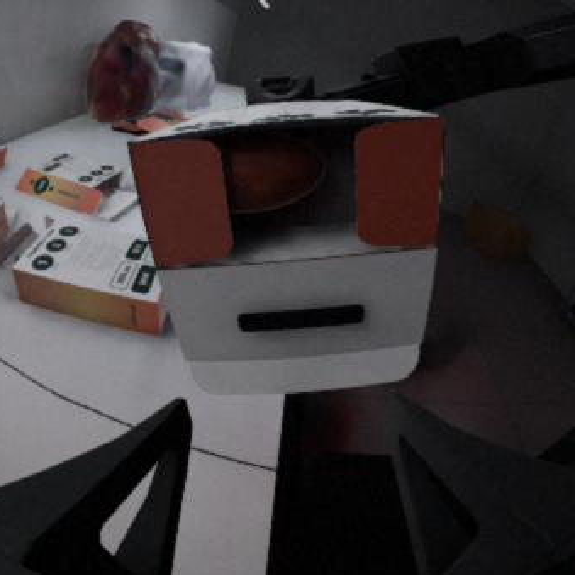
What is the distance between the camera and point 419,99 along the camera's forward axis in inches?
15.55

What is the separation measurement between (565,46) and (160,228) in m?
0.477

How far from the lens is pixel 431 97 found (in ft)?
1.306

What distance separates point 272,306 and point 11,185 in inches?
27.67

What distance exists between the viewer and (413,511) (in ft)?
0.259

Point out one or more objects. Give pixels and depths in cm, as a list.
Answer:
- dark red bag (117, 63): 81.2 cm

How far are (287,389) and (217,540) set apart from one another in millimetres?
174

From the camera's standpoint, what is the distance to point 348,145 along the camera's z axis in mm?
132

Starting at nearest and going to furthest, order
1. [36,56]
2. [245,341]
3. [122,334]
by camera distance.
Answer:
[245,341]
[122,334]
[36,56]

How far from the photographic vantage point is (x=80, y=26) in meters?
0.715

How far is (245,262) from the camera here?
132 millimetres

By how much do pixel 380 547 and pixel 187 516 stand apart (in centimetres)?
63.6

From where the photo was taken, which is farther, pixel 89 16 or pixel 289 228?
pixel 89 16

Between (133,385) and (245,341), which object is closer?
(245,341)

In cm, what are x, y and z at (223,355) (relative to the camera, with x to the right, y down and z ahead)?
(-3.0, 3.3, 15.8)

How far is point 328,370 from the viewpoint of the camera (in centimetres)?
16.0

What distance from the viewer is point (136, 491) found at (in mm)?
231

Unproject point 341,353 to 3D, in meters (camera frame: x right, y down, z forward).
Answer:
(0.026, 0.032, 0.158)
